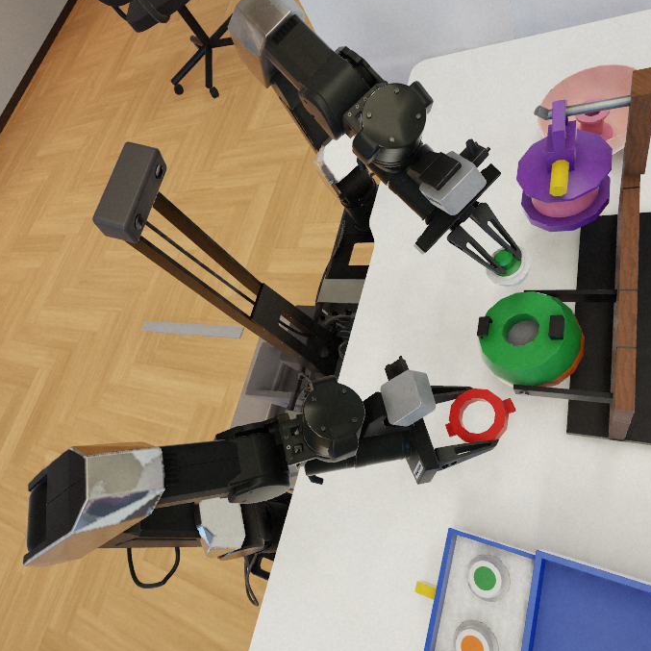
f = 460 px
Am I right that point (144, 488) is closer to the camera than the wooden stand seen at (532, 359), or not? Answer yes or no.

Yes.

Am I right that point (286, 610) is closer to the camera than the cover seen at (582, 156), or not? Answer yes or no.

No.

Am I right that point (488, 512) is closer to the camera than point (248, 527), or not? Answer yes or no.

Yes.

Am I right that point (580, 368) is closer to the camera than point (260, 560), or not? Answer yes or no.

Yes.

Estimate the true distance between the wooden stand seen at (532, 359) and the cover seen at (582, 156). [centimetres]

Around 23.9cm.

